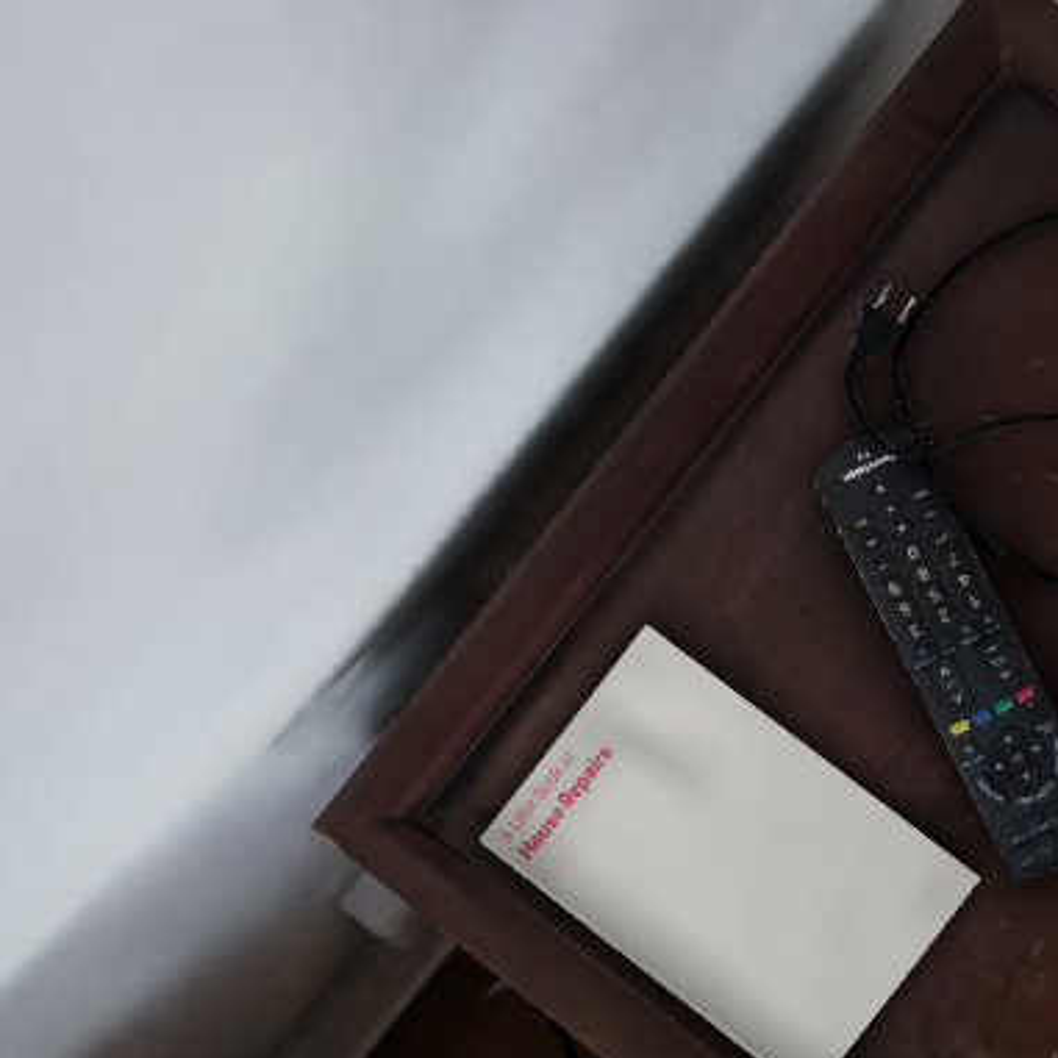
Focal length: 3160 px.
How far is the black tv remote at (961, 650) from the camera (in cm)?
140.1
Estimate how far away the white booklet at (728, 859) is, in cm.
140.6
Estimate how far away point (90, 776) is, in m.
1.24
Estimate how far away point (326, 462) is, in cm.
123.2
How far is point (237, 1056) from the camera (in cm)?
179.1
